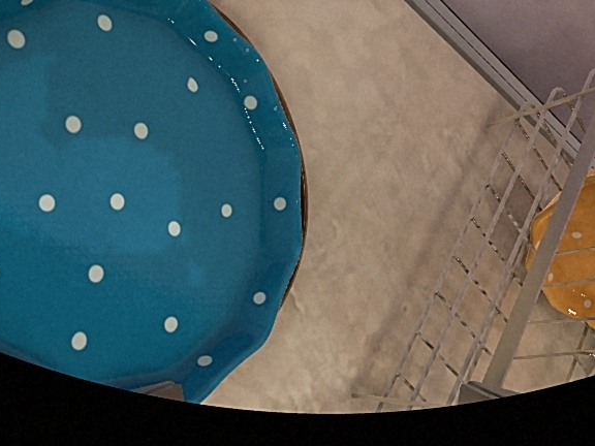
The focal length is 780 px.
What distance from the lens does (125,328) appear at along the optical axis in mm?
346

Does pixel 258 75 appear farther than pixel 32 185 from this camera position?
Yes

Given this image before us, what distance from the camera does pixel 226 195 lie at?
39.2 centimetres

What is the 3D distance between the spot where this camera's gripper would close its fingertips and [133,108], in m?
0.249

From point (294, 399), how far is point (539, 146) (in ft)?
1.015

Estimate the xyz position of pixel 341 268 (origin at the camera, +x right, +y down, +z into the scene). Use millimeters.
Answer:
(27, 28, 472)

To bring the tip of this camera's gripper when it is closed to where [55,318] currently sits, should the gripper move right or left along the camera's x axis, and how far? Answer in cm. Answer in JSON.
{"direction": "left", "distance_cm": 10.2}

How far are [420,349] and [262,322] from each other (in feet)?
0.553

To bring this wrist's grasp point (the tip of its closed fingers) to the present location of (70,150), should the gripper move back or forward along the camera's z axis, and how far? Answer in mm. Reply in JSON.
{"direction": "forward", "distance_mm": 198}

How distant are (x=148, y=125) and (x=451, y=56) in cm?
26.9

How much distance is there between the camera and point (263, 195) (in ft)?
1.337

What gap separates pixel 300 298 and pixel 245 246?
6.6 centimetres

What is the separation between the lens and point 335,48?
0.474 m

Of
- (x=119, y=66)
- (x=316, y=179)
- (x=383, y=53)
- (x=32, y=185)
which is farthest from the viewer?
(x=383, y=53)

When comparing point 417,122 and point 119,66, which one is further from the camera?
point 417,122

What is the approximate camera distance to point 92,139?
0.339 meters

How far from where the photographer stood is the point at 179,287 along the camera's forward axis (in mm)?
368

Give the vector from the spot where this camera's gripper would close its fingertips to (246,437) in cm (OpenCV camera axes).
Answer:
(-0.5, -2.6, -11.6)

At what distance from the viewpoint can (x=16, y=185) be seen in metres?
0.314

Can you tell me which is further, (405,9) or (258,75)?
(405,9)

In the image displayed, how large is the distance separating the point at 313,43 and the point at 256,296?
16.1 centimetres

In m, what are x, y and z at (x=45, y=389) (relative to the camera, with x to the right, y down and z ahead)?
(-0.005, 0.004, 0.017)

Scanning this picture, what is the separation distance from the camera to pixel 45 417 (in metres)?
0.018

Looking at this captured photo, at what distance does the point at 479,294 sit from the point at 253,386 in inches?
8.29

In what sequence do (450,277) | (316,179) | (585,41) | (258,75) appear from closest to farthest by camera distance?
(258,75)
(316,179)
(450,277)
(585,41)

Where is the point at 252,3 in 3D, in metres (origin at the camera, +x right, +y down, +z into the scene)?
(-0.025, -0.121, 0.433)

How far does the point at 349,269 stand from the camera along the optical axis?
47.7 cm
